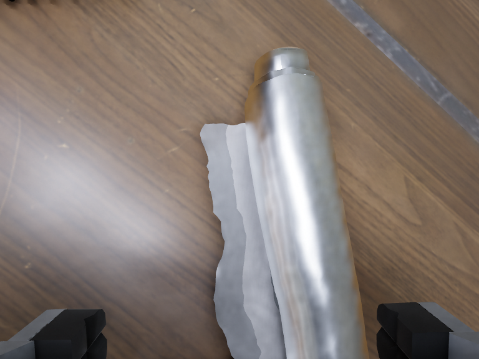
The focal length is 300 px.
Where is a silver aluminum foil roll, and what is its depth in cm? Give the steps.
Location: (295, 177)
Opposite edges: (219, 218), (342, 200)
Size in the image = sqrt((342 - 219)**2 + (218 - 200)**2) = 124 px
Actual size ~ 7.4 cm
Distance from the camera = focal length * actual size / size in the image = 300 * 7.4 / 124 = 17.9 cm
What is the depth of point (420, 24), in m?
0.259
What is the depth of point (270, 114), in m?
0.171
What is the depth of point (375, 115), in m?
0.238
